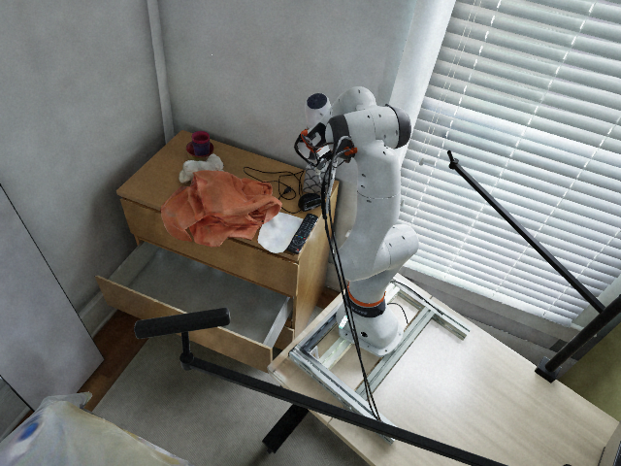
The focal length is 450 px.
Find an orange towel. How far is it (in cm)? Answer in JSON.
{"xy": [227, 200], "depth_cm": 166.6}
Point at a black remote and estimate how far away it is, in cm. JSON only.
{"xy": [308, 227], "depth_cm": 173.7}
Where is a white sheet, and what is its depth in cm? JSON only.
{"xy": [278, 238], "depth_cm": 171.3}
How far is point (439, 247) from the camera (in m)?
1.92
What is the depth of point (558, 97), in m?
1.35
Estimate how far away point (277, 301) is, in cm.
205.6
